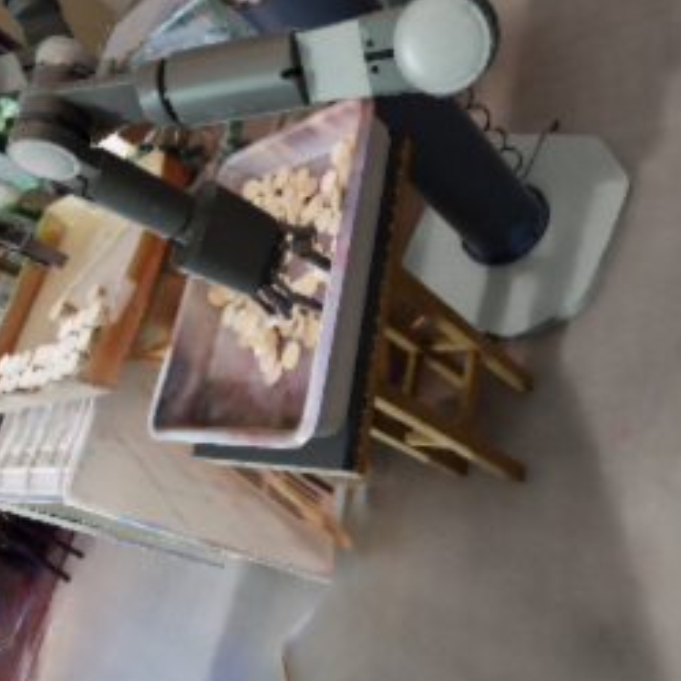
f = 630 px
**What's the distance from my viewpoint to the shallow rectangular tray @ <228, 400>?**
approx. 89.2 cm

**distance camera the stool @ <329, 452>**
approx. 72.7 cm

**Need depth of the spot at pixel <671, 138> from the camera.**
approx. 120.5 cm

